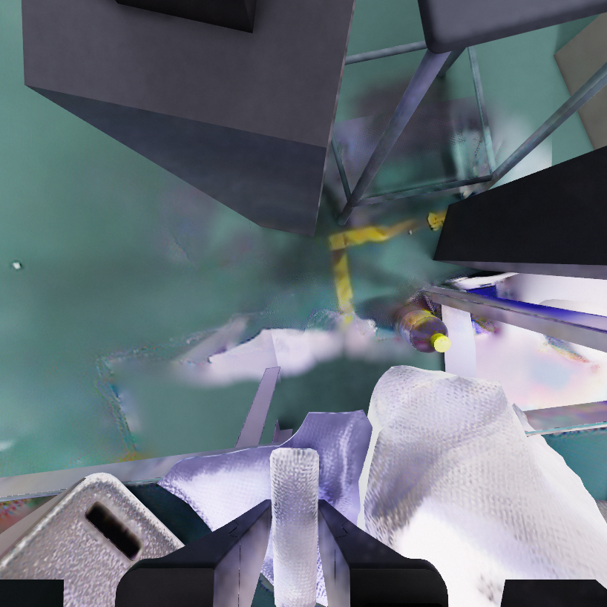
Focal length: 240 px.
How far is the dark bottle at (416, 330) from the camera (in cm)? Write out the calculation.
Actual size ≈ 8.3 cm
Edges: (407, 342), (430, 313)
Apparent size = √((430 − 407)² + (342 − 313)²) = 37 px
Depth = focal length × actual size / apparent size = 240 × 8.3 / 37 = 53.8 cm
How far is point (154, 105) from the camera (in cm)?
11.0
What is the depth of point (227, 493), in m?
0.143
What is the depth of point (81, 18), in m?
0.104
